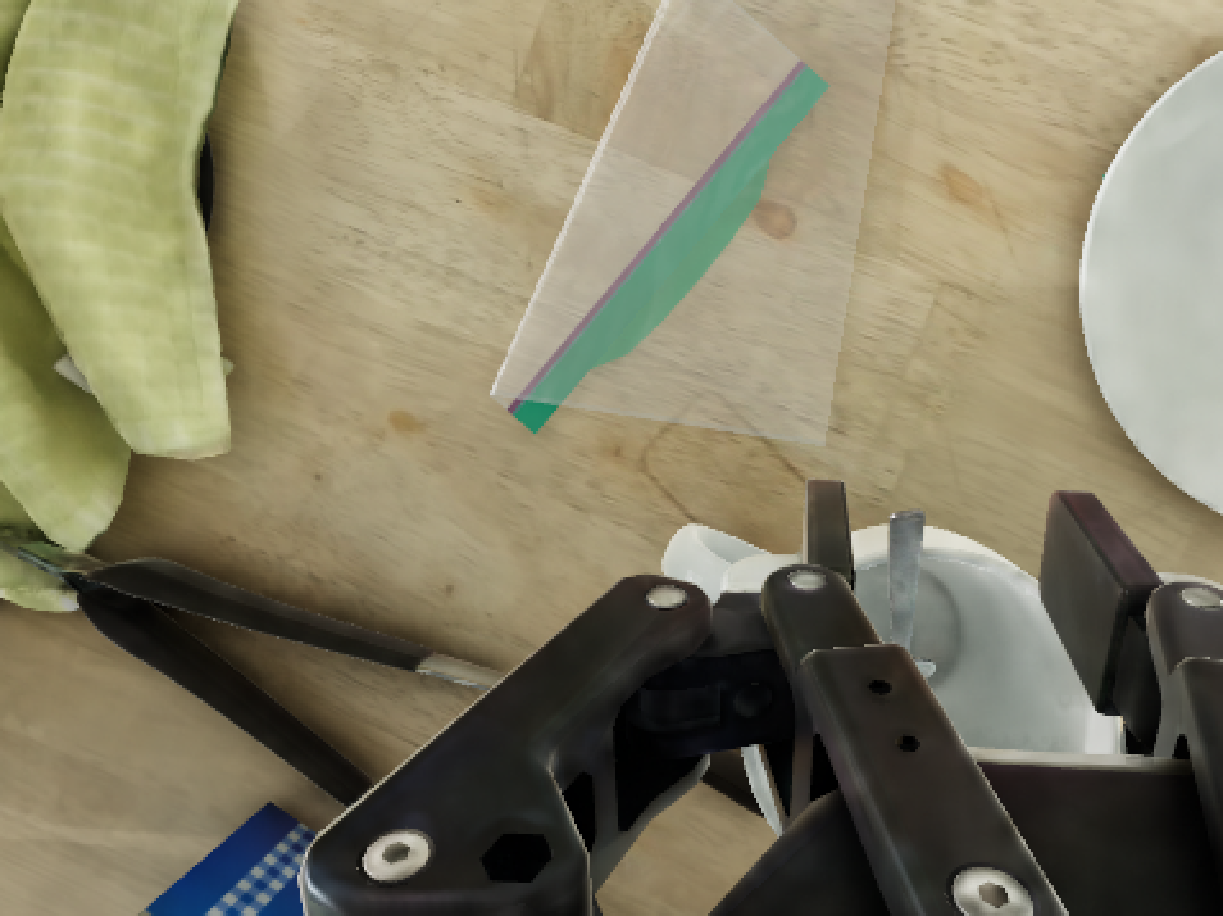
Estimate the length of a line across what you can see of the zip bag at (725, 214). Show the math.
Real size ~ 10.1 cm
Edges: (579, 191), (858, 235)
Apparent size = sqrt((858 - 579)**2 + (235 - 191)**2) = 282 px
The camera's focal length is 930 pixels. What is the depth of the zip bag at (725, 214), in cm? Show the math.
Distance = focal length * real size / apparent size = 930 * 10.1 / 282 = 33.3 cm
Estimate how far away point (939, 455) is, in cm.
33.7
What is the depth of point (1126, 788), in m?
0.09
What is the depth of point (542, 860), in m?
0.08
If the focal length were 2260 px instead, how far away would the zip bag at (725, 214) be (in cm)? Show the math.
Distance = focal length * real size / apparent size = 2260 * 10.1 / 282 = 80.9 cm
